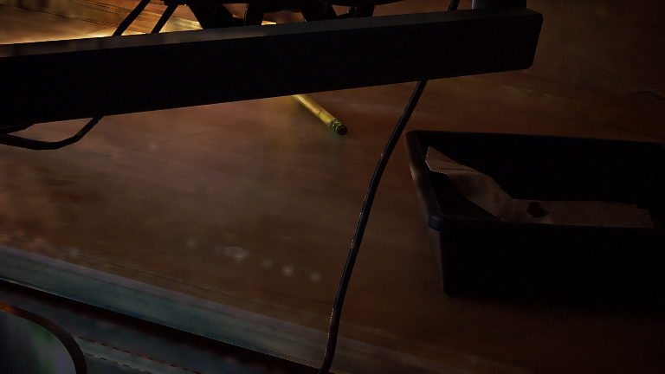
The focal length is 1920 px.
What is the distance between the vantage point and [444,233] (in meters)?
1.051

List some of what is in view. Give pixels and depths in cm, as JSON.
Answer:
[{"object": "yellow pencil", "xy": [304, 98], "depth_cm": 140.9}]

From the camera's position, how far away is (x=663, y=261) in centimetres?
106.1

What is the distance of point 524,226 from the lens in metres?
1.043

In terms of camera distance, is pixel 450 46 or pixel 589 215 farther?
pixel 589 215

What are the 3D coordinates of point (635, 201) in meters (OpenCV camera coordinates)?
(0.191, 0.009, 1.208)

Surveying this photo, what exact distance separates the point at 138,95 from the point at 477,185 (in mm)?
439

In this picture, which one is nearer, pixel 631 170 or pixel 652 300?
pixel 652 300

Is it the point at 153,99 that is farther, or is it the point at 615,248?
the point at 615,248

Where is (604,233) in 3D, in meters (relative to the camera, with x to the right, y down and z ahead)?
(0.148, 0.025, 1.045)

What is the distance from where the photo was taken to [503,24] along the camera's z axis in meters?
0.819

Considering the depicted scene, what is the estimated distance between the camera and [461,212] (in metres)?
1.201

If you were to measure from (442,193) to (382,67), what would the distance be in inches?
16.92

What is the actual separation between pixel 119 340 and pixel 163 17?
19.6 centimetres

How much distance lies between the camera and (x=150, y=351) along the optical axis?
3.567 ft

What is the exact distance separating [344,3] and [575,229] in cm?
22.3

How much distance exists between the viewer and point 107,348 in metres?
1.099

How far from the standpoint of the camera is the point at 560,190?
1.205 metres
